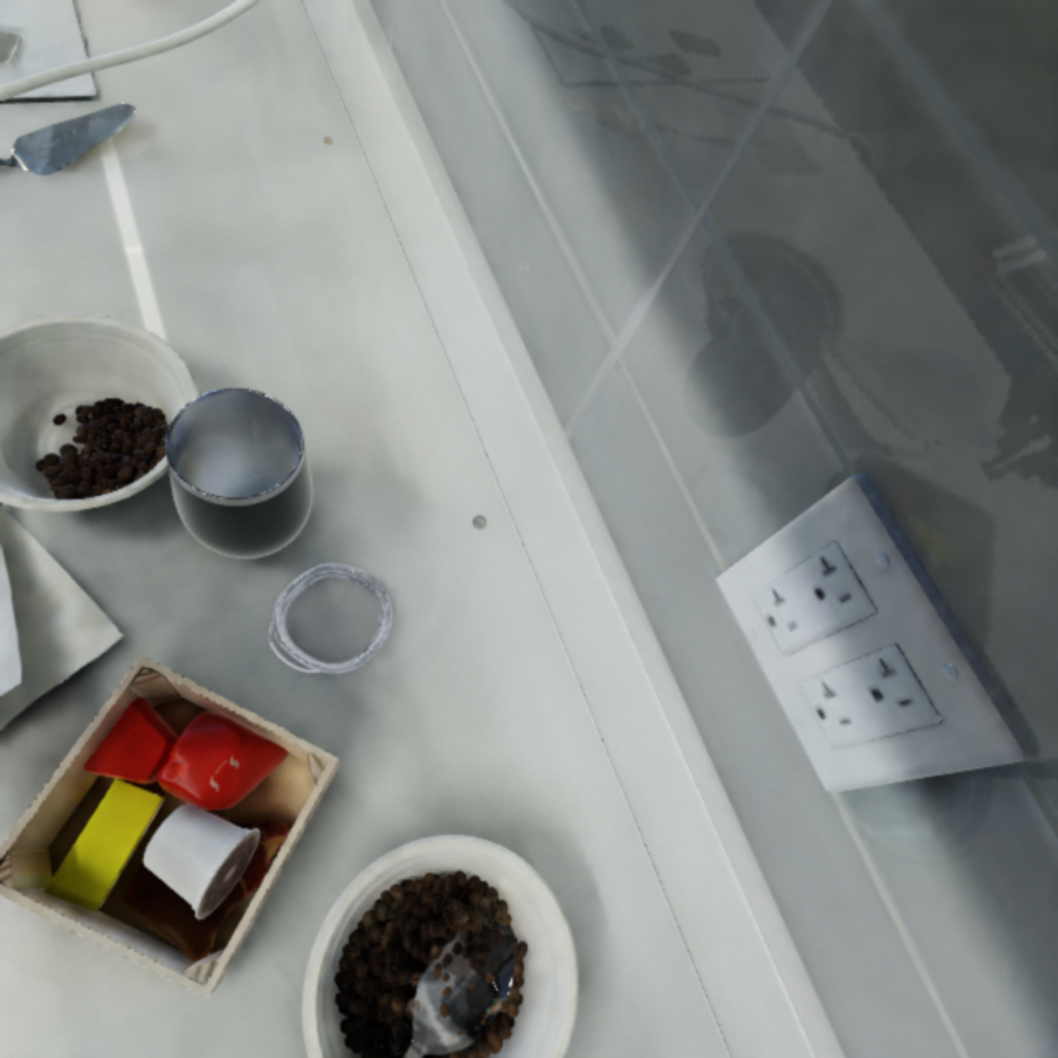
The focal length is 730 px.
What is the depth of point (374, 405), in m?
0.611
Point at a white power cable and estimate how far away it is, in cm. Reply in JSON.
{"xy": [161, 48], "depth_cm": 56.6}
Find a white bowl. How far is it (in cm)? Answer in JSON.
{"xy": [552, 1024], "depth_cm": 42.3}
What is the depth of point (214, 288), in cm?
61.7
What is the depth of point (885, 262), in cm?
25.6
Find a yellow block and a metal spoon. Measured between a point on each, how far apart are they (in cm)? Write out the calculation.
Yellow block: pixel (134, 814), depth ≈ 42.2 cm
Metal spoon: pixel (427, 1025), depth ≈ 42.1 cm
Offset across the image ≈ 20.8 cm
Depth offset = 42.2 - 42.1 = 0.1 cm
Total distance = √(offset across the image² + depth offset²) = √(20.8² + 0.1²) = 20.8 cm
